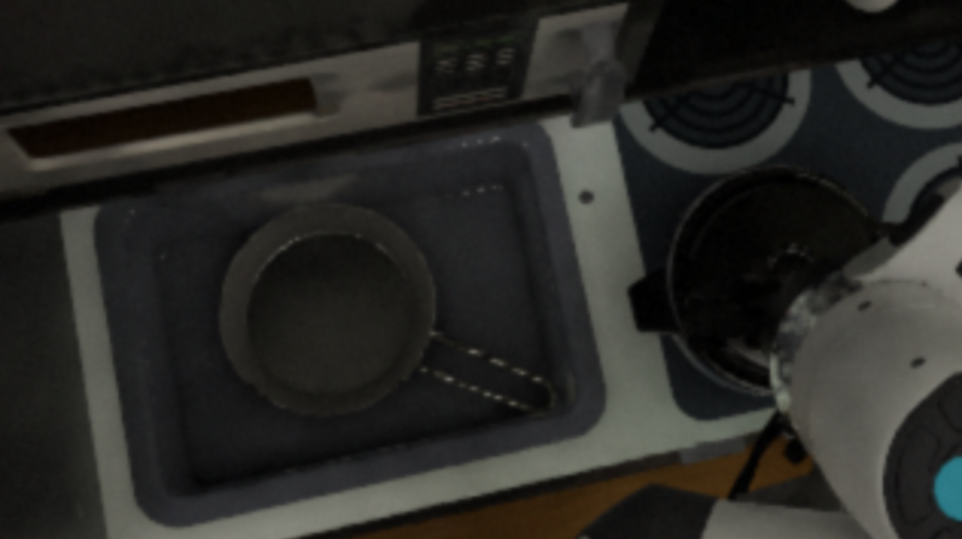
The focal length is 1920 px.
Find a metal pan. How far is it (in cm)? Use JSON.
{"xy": [336, 299], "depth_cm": 113.6}
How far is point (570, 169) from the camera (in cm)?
110.8
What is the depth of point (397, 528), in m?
1.55
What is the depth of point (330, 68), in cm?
77.0
